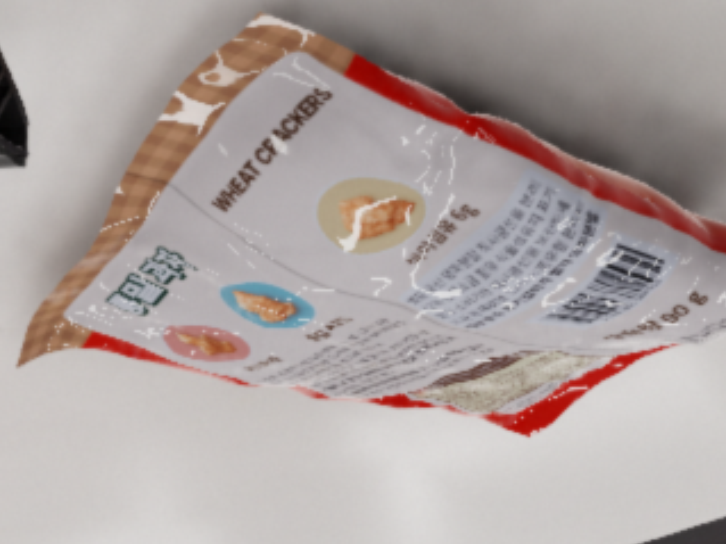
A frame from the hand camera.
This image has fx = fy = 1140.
> Which is farther away in this picture, the snack bag at 408,210 or point 549,338?
point 549,338
> Of point 454,520 and point 285,299, which is a longer way from the camera?
point 454,520
> How much farther off is point 722,360 than point 481,367, in cm?
10.6
> I want to know how far point 1,201 is from the camera. Answer in cm.
31.9
